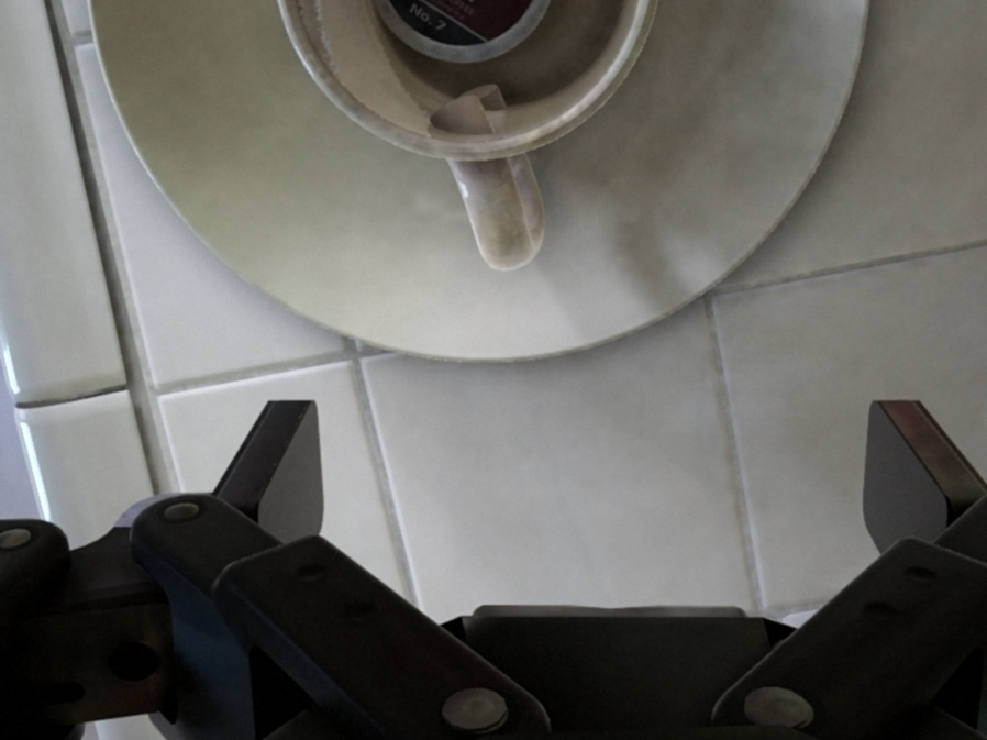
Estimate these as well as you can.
Estimate how far the spot at (466, 561) sits to the left or right of the gripper tips. I need it in millimetres. Count left as positive.
+37
how much do we shift the wrist sideways to center the fingers on the spot at (286, 186)
I need it in millimetres. Use signs: + is left.
+87
How far forward until the jaws are level with the spot at (286, 186), in millimetres?
159
How far ahead of the fingertips, along the gripper's axis, is the spot at (466, 561), in millimetres?
165
How far should the fingers shift up or down, in the wrist frame, to be in line with the spot at (286, 186), in millimetres? Count up as positive.
+5
